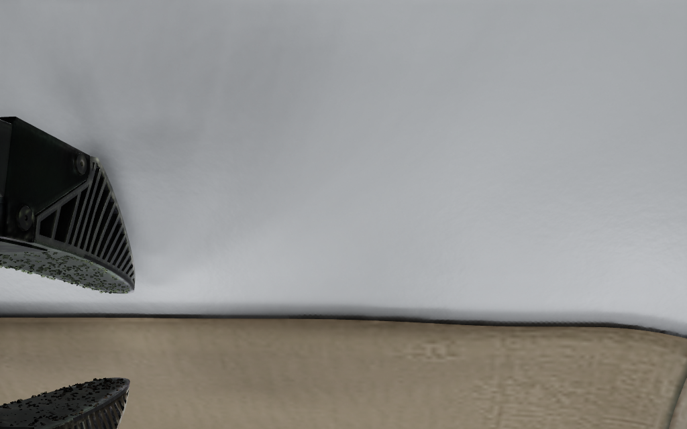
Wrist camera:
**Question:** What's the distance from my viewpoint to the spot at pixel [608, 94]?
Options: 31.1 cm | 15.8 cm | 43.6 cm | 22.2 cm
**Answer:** 15.8 cm

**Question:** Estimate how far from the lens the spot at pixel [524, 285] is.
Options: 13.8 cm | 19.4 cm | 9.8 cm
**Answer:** 19.4 cm

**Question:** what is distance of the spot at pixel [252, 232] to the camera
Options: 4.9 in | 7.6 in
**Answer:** 7.6 in

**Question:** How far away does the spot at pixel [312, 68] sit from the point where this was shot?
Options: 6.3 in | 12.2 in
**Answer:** 6.3 in

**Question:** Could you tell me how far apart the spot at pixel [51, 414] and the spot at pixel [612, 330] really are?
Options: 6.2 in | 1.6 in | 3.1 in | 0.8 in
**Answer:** 6.2 in

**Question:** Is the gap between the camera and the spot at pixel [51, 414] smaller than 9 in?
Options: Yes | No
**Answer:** Yes

